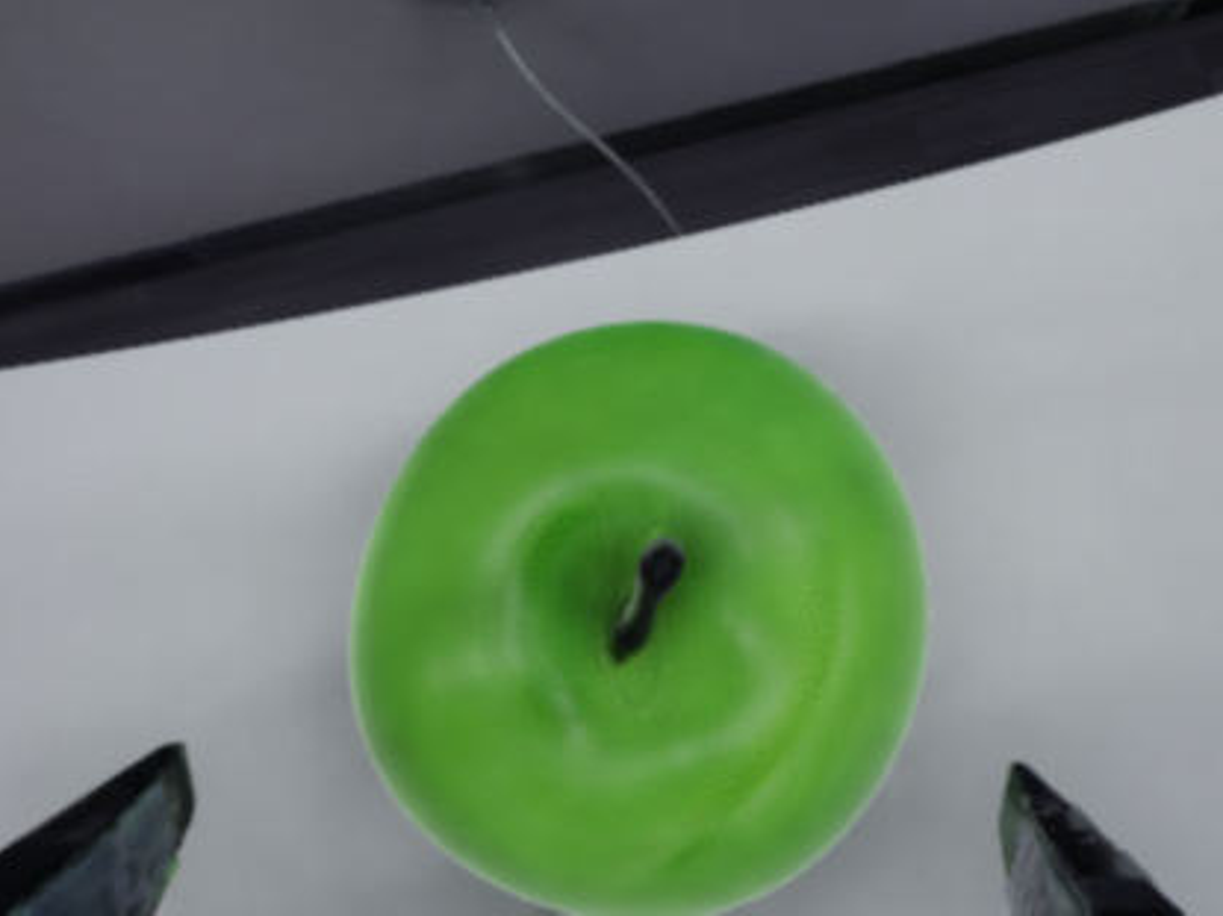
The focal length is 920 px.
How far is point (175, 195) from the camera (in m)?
0.739
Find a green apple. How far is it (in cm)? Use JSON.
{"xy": [576, 670], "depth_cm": 10.5}
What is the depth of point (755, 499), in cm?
10.5
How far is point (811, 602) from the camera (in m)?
0.105
